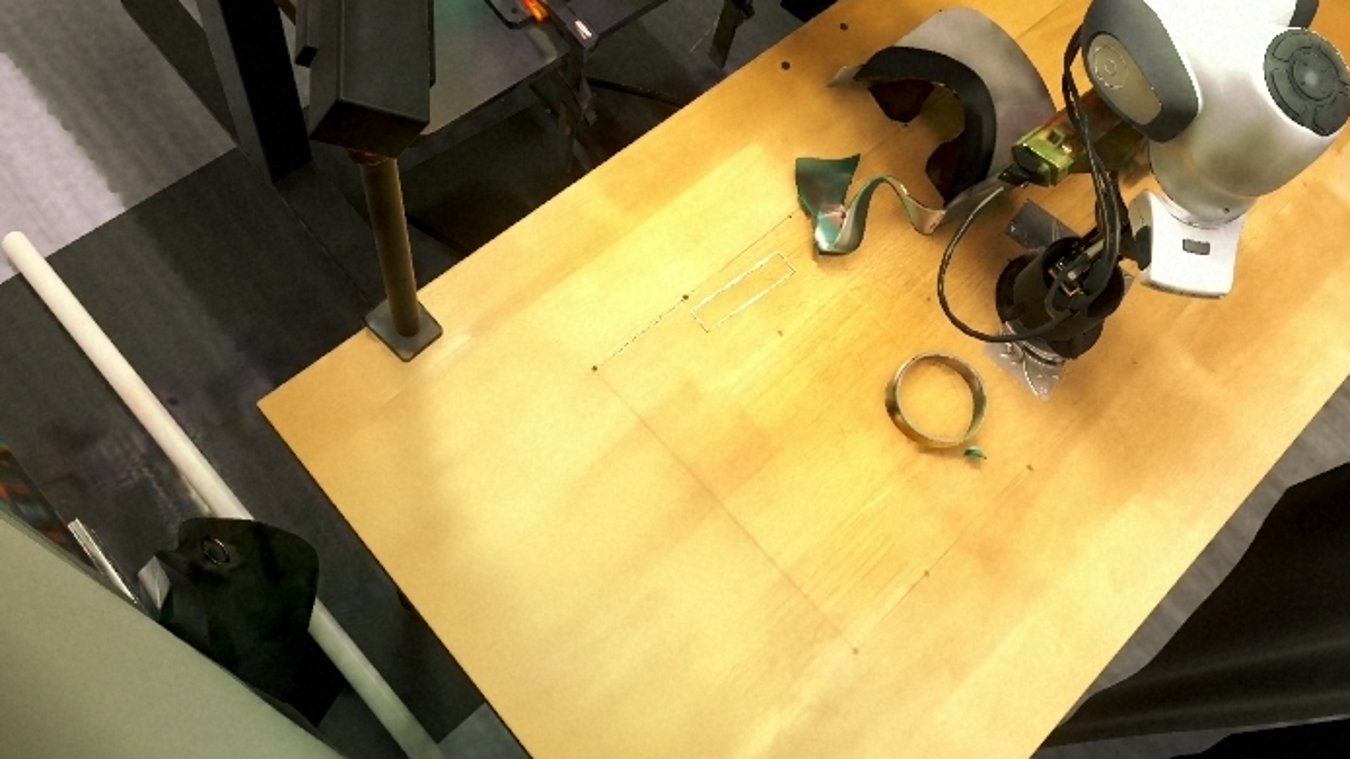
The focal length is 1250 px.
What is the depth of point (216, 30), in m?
1.538
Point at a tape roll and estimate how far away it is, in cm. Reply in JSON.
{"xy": [895, 382], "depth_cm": 105.9}
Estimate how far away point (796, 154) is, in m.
1.161
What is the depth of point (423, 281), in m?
1.938
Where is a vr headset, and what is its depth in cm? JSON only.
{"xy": [938, 41], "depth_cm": 116.8}
